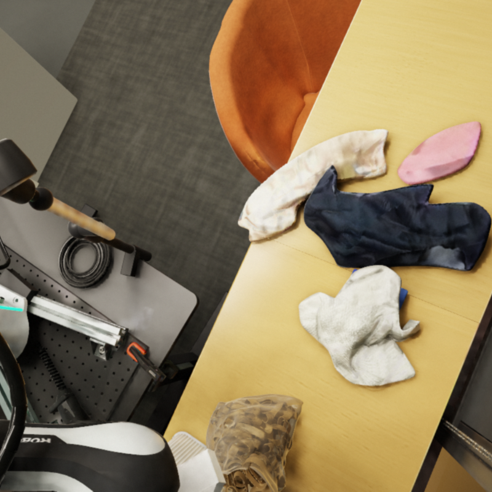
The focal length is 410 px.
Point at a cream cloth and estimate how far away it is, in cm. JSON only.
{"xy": [266, 204], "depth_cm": 86.8}
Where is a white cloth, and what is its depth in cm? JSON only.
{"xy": [374, 360], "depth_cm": 77.1}
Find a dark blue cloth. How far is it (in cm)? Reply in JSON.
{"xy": [391, 218], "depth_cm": 78.3}
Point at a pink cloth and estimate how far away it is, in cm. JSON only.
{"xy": [426, 168], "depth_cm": 82.2}
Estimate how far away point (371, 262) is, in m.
0.811
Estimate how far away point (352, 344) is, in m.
0.755
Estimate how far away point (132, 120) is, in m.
1.962
